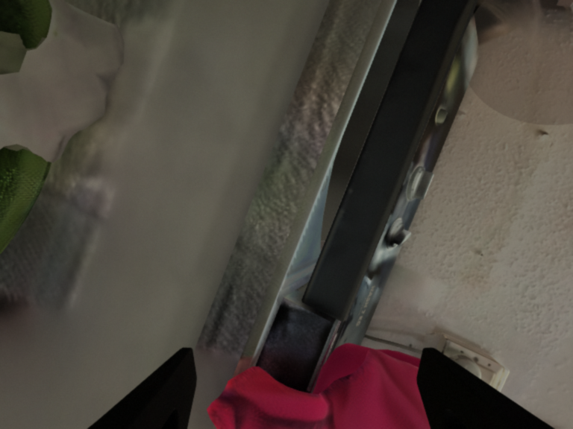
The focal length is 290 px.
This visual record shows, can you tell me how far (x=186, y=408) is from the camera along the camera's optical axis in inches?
3.13

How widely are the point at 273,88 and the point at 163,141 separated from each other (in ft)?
0.30

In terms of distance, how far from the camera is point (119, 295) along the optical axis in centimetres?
21.8

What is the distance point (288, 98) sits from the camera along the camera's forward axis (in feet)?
0.62

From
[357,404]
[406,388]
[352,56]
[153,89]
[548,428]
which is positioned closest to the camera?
[548,428]

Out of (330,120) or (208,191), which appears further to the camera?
(208,191)

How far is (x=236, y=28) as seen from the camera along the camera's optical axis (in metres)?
0.20

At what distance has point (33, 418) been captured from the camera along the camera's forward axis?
23.5 centimetres

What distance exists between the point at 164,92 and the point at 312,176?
14.2 centimetres

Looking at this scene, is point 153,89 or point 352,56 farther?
point 153,89

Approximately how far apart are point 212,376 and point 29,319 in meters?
0.19

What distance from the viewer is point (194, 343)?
0.20m

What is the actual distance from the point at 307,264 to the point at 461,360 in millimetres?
421

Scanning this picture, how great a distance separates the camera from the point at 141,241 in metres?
0.21

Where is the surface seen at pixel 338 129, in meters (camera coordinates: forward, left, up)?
(0.162, -0.029, 0.048)

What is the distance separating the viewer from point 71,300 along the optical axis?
232mm

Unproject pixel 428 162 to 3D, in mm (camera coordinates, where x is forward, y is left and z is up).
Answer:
(515, -255, 93)
